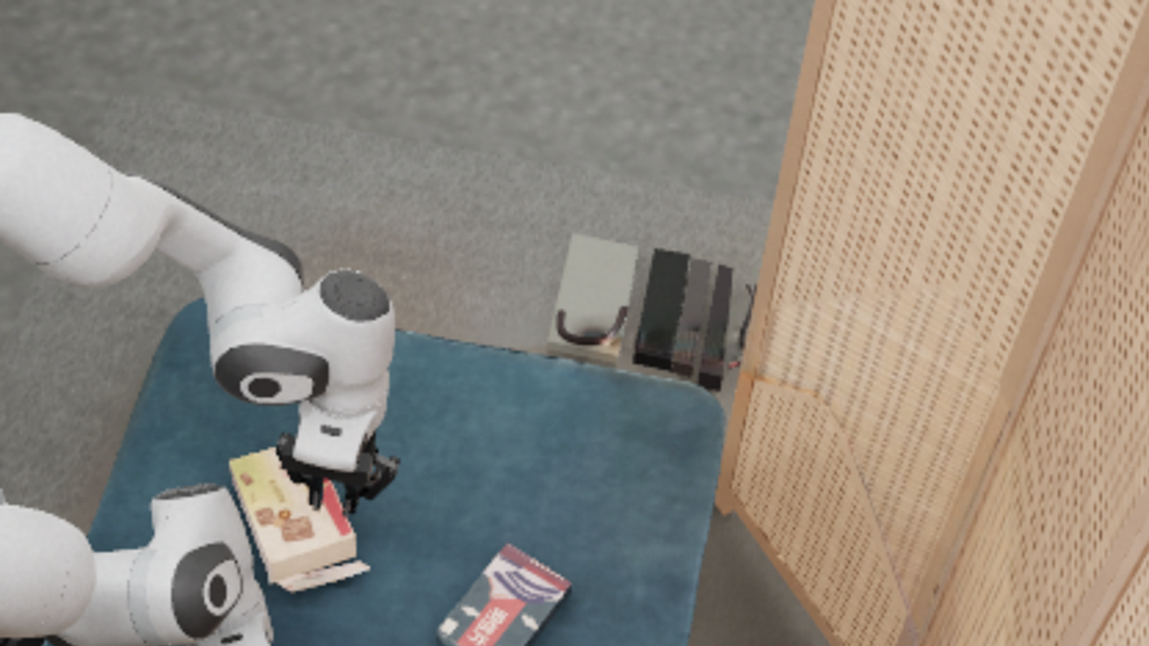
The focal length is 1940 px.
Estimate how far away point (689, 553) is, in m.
2.326
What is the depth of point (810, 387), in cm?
278.0
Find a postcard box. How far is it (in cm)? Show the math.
Position in the image: (498, 592)
Edges: (472, 588), (538, 637)
Apparent size = sqrt((538 - 472)**2 + (637 - 588)**2) = 82 px
Actual size ~ 9.7 cm
Depth = focal length * actual size / apparent size = 1940 * 9.7 / 82 = 229.5 cm
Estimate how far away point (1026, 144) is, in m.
2.103
